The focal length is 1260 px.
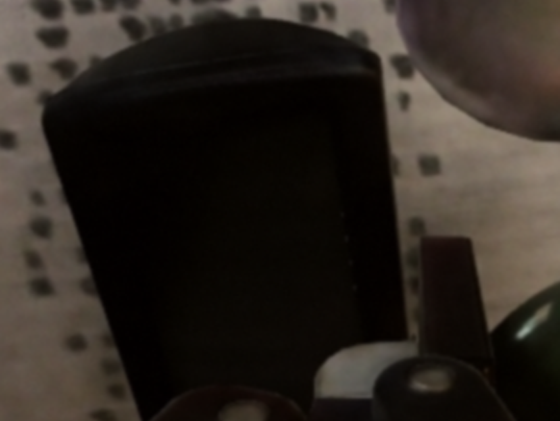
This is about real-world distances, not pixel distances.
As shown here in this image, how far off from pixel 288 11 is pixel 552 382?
0.136 m

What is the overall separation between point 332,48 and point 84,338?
0.323ft

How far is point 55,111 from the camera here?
229 mm

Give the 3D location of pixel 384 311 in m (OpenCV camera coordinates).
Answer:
(0.020, 0.020, 0.246)

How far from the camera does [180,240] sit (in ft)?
0.794

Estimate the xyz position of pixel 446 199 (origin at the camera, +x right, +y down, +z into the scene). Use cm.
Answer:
(3.5, -0.2, 26.1)

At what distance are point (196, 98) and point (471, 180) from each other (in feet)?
0.218

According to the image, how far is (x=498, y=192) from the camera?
26.0 centimetres

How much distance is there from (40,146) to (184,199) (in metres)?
0.049

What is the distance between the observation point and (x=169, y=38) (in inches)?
9.22

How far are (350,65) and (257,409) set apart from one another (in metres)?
0.113

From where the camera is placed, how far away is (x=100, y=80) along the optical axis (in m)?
0.229

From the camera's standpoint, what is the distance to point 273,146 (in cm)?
23.0

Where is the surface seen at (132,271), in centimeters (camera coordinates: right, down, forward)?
(-2.8, 1.2, 24.5)

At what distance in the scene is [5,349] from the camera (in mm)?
289

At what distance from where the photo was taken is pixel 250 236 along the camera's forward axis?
241 mm

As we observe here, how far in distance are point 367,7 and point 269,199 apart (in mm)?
49

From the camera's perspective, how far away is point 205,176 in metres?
0.234
